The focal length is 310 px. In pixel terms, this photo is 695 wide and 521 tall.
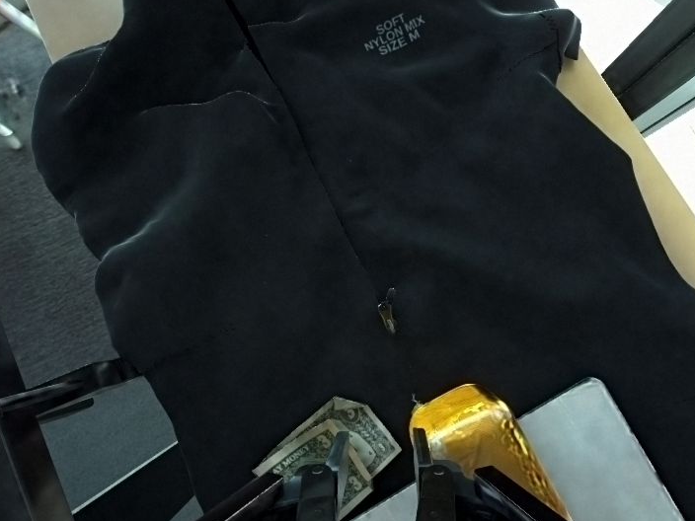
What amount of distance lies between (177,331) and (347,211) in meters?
0.157

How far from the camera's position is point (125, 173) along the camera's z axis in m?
0.296

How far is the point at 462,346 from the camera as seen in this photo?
0.794 feet

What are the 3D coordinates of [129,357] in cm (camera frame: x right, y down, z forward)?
(-15.4, 7.1, 25.6)

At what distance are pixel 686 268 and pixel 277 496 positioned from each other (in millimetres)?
350

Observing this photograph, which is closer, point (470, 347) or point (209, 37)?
point (470, 347)

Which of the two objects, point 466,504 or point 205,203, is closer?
point 466,504

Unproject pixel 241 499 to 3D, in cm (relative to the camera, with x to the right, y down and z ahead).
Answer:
(-3.4, 8.2, 11.4)

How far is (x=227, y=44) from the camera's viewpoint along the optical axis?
0.965 feet

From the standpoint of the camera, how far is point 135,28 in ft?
0.926

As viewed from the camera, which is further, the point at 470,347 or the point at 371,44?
the point at 371,44

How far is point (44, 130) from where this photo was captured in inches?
11.66

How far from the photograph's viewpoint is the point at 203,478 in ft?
0.814

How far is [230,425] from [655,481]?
320mm

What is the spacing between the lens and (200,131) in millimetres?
272

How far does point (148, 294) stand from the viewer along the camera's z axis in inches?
9.94

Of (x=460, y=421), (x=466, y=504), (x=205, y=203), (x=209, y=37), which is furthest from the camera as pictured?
(x=209, y=37)

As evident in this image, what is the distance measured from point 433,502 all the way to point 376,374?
0.150m

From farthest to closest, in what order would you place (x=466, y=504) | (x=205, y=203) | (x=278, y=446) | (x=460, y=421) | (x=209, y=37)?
(x=209, y=37) → (x=205, y=203) → (x=278, y=446) → (x=460, y=421) → (x=466, y=504)

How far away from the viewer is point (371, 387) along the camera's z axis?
245 millimetres

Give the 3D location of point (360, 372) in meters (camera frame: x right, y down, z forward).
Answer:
(0.016, 0.088, 0.246)

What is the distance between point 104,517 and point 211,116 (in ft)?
1.399

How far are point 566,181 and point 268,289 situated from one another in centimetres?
25.5
